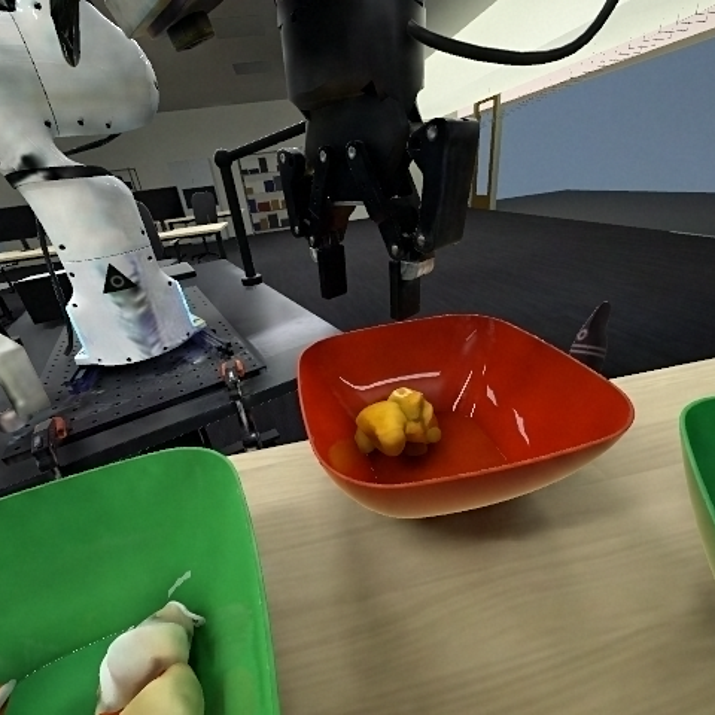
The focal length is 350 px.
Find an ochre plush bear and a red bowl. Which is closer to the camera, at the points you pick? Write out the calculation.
Ochre plush bear: pixel (388, 431), depth ~ 26.7 cm
Red bowl: pixel (480, 364), depth ~ 33.7 cm
Compare the depths: 26.7 < 33.7
Answer: ochre plush bear
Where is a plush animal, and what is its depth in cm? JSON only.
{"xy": [146, 669], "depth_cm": 15.3}
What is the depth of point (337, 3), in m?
0.153
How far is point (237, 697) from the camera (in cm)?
14.6
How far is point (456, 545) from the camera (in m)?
0.225
